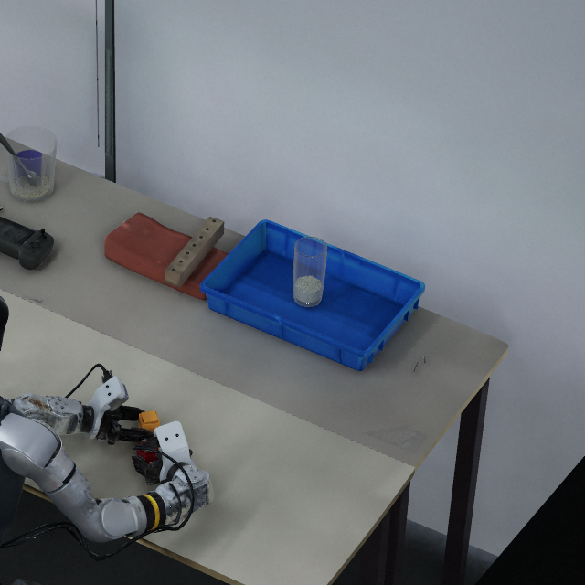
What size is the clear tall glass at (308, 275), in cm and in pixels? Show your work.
Actual size ≈ 13.6 cm
Opposite edges: (307, 307), (311, 236)
Size in the image = √((311 - 307)² + (307 - 236)²) = 71 px
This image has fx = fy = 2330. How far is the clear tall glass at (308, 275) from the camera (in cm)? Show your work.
Depth = focal length · actual size / size in the image = 2330 · 13.6 / 71 = 446.3 cm
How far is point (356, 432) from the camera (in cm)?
417.2
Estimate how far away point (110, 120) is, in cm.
483.4
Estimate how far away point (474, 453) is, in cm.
451.8
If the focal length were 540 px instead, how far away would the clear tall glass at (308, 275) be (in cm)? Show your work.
Depth = focal length · actual size / size in the image = 540 · 13.6 / 71 = 103.4 cm
